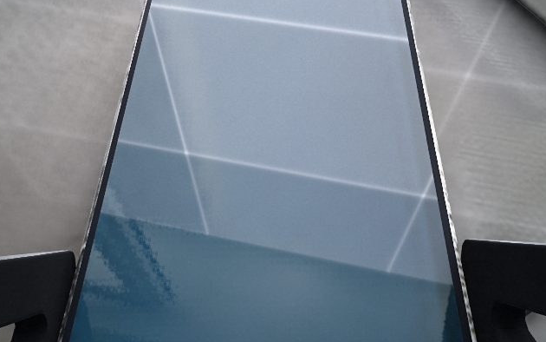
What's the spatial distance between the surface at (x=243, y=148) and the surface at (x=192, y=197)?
16 mm
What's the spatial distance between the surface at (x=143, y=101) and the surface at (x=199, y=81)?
15 mm
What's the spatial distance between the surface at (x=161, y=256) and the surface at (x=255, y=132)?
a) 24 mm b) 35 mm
b
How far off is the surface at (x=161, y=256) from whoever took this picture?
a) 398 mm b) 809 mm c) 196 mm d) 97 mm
d
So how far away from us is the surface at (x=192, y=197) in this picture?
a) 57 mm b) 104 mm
b
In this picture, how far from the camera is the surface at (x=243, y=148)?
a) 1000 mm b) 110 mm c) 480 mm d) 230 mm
b
